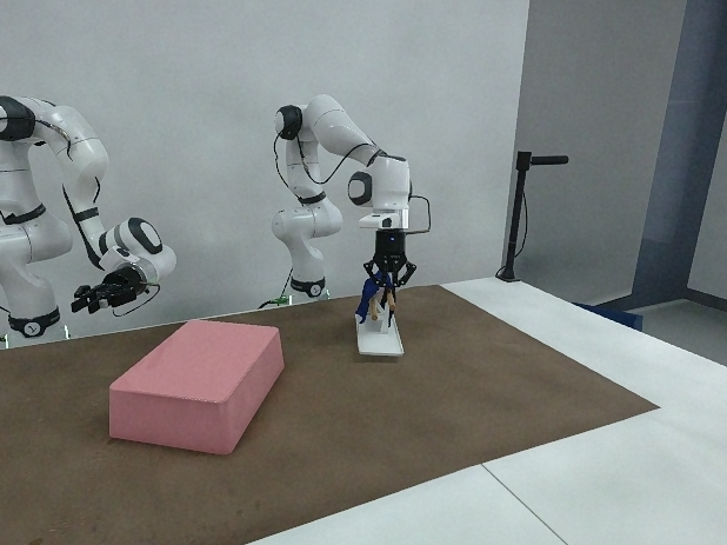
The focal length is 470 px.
From the viewpoint of this photo, the white towel rack at (375,329) is 1.27 metres away.
From the viewpoint of this photo, the pink box at (187,378) is 0.86 metres away.
From the viewpoint of this photo, the point at (615,511) is 0.75 metres away.
From the viewpoint of this photo, the point at (502,15) is 2.14 metres away.
From the viewpoint of this photo, the point at (407,70) is 2.01 metres away.
